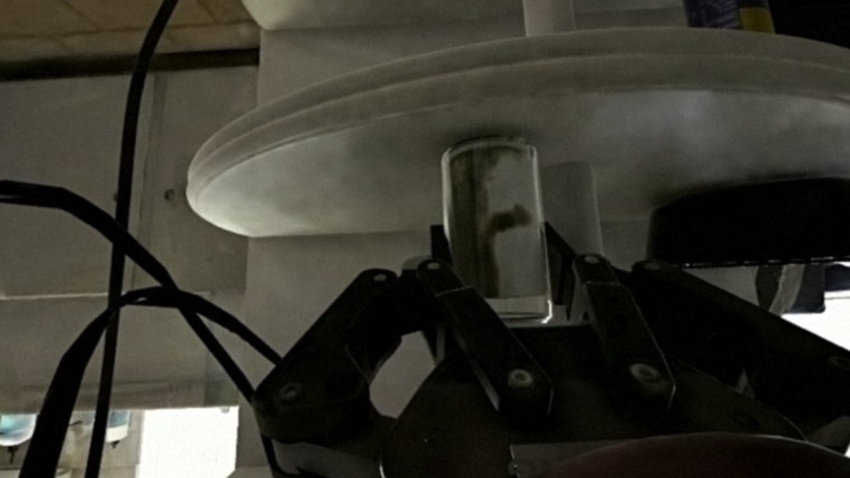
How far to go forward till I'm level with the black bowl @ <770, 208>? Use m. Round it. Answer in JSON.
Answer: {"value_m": 0.06}
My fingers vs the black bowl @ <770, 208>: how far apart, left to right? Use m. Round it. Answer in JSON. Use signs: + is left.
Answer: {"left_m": -0.20}
